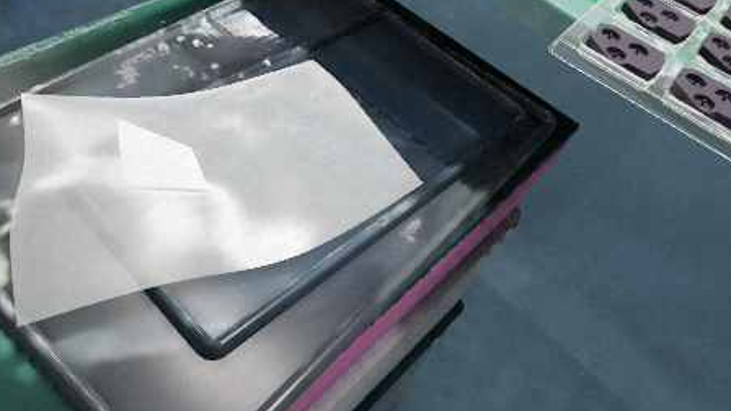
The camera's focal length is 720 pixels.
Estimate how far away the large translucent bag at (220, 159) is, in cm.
53.7
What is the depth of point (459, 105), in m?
0.650
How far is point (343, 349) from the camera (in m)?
0.458
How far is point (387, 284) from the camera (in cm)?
49.1
